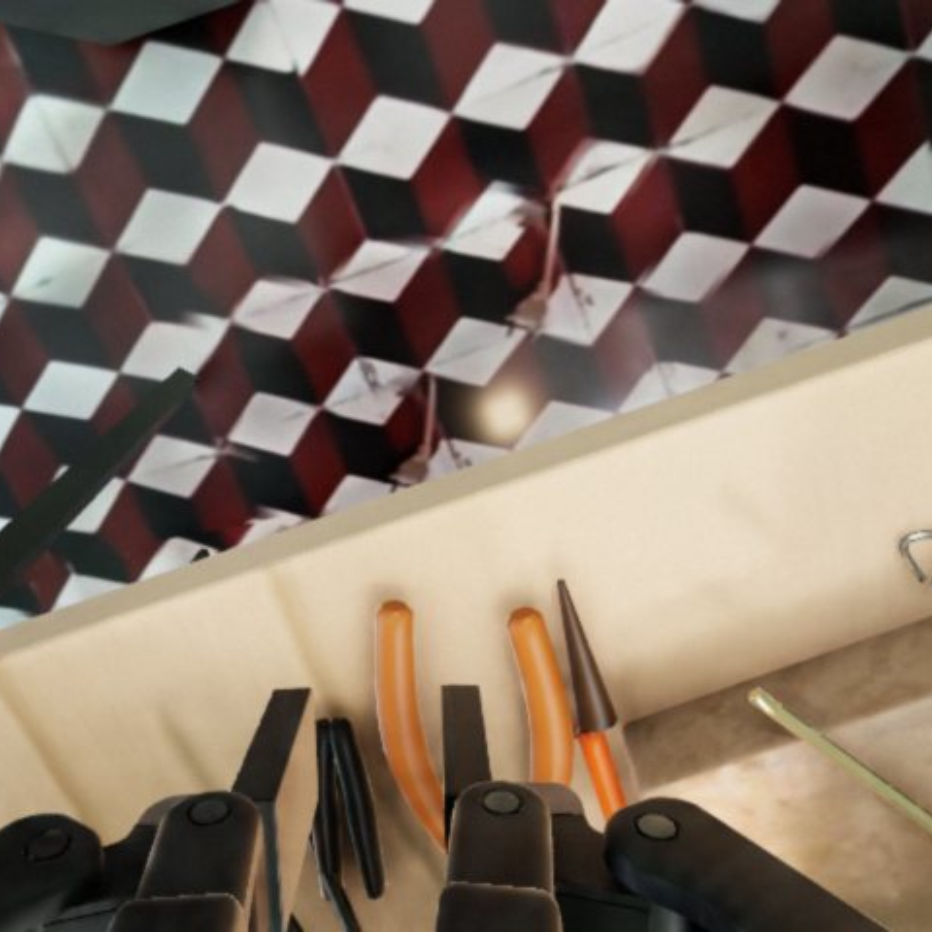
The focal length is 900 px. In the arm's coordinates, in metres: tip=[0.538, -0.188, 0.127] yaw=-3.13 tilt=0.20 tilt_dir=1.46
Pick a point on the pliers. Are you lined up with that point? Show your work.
Pliers: at (399, 752)
Spot straight below the gripper: (398, 578)
Offset right in the picture ≈ 0.000 m
Offset up in the picture ≈ -0.042 m
Picture right, in the arm's axes = (cos(yaw), sin(yaw)) = (cos(-3.13), sin(-3.13)) = (-1.000, -0.012)
Picture up, in the arm's axes = (-sin(yaw), cos(yaw)) = (0.012, -1.000)
Move = offset right × picture right + offset up × picture up = 0.000 × (-1.000, -0.012) + (-0.042) × (0.012, -1.000) = (-0.001, 0.042) m
Target = tip + move = (0.538, -0.188) + (-0.001, 0.042) = (0.537, -0.146) m
Distance to move = √((-0.001)² + 0.042²) = 0.042 m
Lined up (within 0.02 m)? 0.042 ≥ 0.02, so no
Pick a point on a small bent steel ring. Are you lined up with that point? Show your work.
Small bent steel ring: at (921, 532)
Spot straight below the gripper: (398, 578)
Offset right in the picture ≈ 0.120 m
Offset up in the picture ≈ 0.013 m
Picture right, in the arm's axes = (cos(yaw), sin(yaw)) = (cos(-3.13), sin(-3.13)) = (-1.000, -0.012)
Picture up, in the arm's axes = (-sin(yaw), cos(yaw)) = (0.012, -1.000)
Move = offset right × picture right + offset up × picture up = 0.120 × (-1.000, -0.012) + 0.013 × (0.012, -1.000) = (-0.120, -0.014) m
Target = tip + move = (0.538, -0.188) + (-0.120, -0.014) = (0.418, -0.202) m
Distance to move = √((-0.120)² + (-0.014)²) = 0.121 m
Lined up (within 0.02 m)? 0.121 ≥ 0.02, so no
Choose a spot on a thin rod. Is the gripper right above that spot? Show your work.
Thin rod: at (907, 810)
Spot straight below the gripper: (398, 578)
Offset right in the picture ≈ 0.114 m
Offset up in the picture ≈ -0.043 m
Picture right, in the arm's axes = (cos(yaw), sin(yaw)) = (cos(-3.13), sin(-3.13)) = (-1.000, -0.012)
Picture up, in the arm's axes = (-sin(yaw), cos(yaw)) = (0.012, -1.000)
Move = offset right × picture right + offset up × picture up = 0.114 × (-1.000, -0.012) + (-0.043) × (0.012, -1.000) = (-0.115, 0.042) m
Target = tip + move = (0.538, -0.188) + (-0.115, 0.042) = (0.423, -0.146) m
Distance to move = √((-0.115)² + 0.042²) = 0.122 m
Lined up (within 0.02 m)? 0.122 ≥ 0.02, so no
